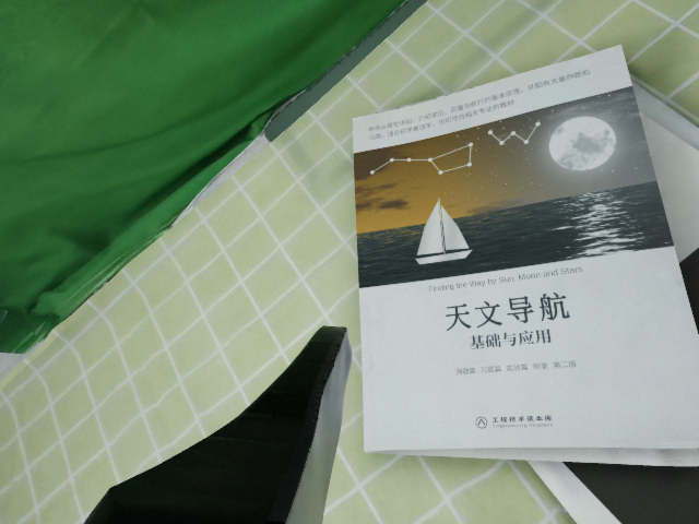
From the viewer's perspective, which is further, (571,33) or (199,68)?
(199,68)

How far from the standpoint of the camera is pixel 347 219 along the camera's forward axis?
389 millimetres

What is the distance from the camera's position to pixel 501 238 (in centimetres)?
29.6

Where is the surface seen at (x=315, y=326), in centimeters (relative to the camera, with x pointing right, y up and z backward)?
(-2.8, -5.2, -37.3)

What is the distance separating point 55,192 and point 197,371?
0.663ft

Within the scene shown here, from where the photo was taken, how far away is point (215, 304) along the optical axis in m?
0.42

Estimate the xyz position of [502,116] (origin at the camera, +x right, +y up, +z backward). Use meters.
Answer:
(0.105, 0.100, -0.317)

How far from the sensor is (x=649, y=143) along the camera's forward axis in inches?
12.06

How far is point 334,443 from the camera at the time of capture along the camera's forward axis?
0.10m

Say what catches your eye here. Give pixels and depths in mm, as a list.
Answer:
- white book (512, 341): 276 mm

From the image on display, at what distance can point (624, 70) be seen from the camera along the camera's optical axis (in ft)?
0.96

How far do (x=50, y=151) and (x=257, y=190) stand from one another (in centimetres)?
16.9

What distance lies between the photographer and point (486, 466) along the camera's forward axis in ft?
0.97

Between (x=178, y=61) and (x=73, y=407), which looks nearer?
(x=178, y=61)

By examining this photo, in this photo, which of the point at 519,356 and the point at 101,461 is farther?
the point at 101,461

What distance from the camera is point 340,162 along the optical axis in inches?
15.97

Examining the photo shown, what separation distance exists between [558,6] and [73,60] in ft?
1.22

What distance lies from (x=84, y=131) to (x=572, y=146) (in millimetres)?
371
